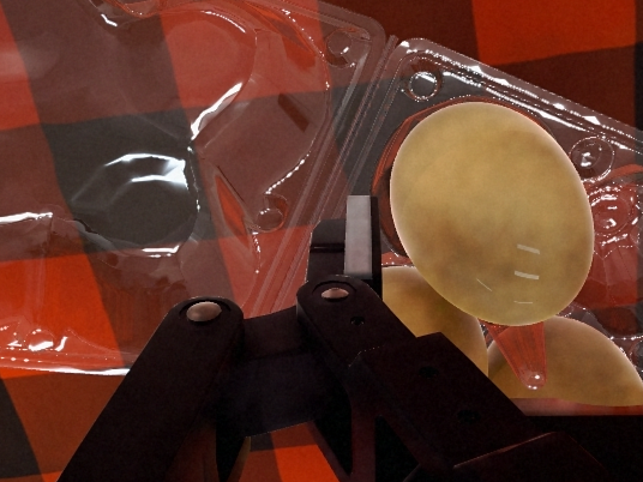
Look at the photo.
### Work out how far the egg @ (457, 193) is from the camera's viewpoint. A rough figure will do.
The egg @ (457, 193) sits about 6 inches away.

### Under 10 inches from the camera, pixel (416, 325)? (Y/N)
Y

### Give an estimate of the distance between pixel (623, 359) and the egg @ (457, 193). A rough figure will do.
roughly 3 inches

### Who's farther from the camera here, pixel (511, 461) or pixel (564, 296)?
pixel (564, 296)

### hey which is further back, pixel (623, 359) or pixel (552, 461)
Probably pixel (623, 359).

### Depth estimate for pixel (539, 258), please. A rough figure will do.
The depth is 6 inches.

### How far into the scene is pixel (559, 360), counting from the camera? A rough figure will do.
Around 7 inches.

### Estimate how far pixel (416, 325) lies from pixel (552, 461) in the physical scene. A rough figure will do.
They're about 4 inches apart.

